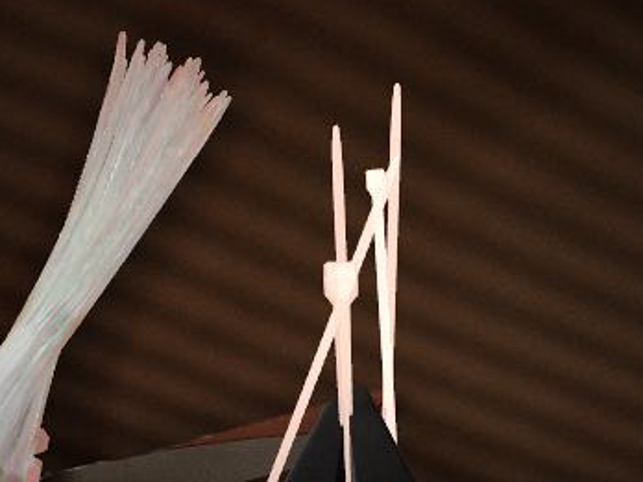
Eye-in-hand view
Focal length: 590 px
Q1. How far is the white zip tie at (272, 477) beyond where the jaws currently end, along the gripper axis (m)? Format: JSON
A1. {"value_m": 0.012}

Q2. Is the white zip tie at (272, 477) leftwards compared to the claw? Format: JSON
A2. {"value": true}

